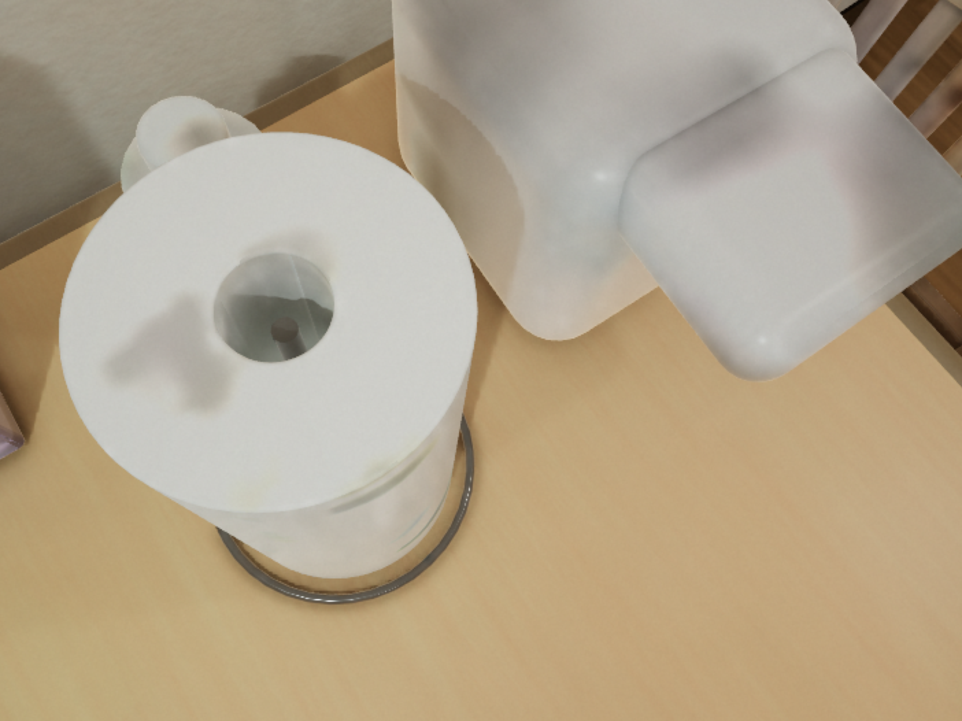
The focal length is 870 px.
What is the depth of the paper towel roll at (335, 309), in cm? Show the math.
Actual span ≈ 13.4 cm
Endpoints: (174, 501), (431, 195)
Span in the image = √((431 - 174)² + (501 - 195)²) = 400 px
Depth = focal length × actual span / span in the image = 870 × 13.4 / 400 = 29.1 cm
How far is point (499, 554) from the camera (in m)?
0.552
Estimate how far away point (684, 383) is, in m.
0.607
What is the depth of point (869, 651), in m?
0.554
